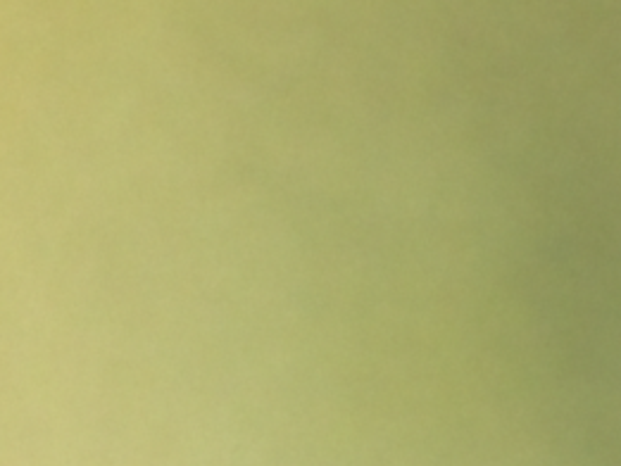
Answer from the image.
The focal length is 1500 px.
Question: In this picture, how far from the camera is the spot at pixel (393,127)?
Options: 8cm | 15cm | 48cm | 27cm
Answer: 15cm

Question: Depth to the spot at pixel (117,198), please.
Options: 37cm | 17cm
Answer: 17cm

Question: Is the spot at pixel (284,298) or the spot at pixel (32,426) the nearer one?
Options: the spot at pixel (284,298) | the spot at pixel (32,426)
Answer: the spot at pixel (284,298)

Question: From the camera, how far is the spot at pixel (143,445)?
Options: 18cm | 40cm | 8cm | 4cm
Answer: 18cm

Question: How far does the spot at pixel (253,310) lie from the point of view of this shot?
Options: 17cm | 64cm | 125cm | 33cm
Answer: 17cm

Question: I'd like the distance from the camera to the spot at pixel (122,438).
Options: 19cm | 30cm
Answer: 19cm

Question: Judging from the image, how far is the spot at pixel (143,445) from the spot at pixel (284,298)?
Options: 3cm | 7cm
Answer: 3cm

